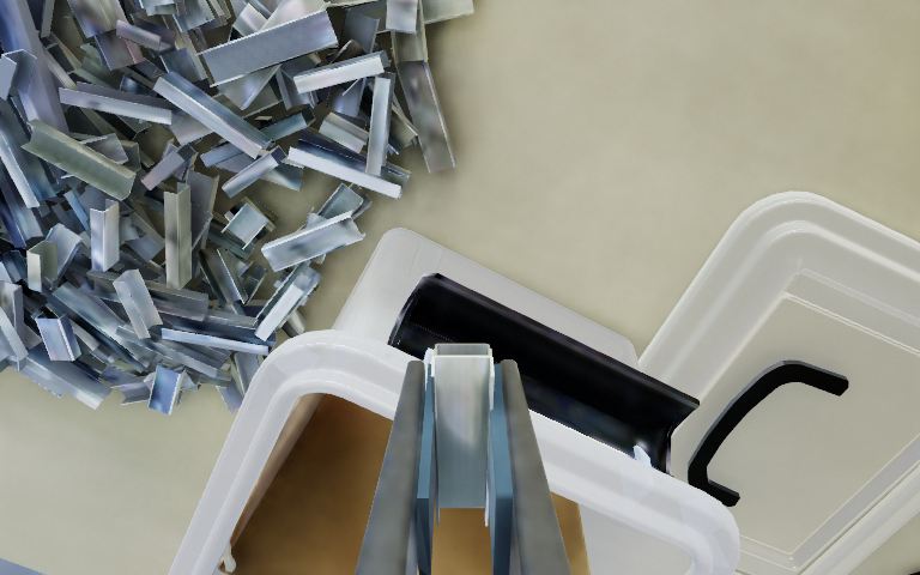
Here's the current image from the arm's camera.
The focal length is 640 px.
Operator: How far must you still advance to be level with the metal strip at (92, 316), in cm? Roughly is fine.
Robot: 15 cm
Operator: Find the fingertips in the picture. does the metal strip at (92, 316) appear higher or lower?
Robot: higher
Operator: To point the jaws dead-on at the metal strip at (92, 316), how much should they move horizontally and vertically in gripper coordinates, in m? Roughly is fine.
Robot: 0.18 m to the left, 0.06 m down
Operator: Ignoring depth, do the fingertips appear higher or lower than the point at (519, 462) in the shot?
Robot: higher
